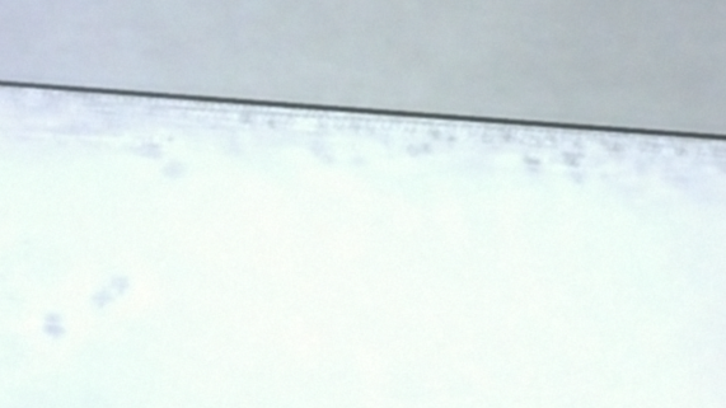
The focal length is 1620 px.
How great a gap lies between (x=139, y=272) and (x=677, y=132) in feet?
0.457

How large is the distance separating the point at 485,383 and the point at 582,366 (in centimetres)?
2.4

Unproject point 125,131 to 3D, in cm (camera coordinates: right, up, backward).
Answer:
(-5.9, 1.8, -40.9)

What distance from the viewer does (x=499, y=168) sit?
0.406 metres

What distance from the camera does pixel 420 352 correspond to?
1.248ft

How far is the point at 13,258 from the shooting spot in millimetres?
390

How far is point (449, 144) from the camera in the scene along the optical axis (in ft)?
1.342

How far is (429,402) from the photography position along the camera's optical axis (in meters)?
0.374

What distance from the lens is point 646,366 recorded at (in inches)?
14.94

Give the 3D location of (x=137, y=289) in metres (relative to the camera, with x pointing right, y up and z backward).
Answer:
(-0.053, -0.020, -0.387)

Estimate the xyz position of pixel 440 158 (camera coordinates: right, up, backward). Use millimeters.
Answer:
(20, 11, -407)

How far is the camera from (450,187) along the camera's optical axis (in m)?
0.403

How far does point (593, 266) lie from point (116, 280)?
4.51 inches

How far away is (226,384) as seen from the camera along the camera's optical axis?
375mm

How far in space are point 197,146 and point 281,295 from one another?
1.82 inches

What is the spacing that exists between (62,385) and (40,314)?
1.9cm

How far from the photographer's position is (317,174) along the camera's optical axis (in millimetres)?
404
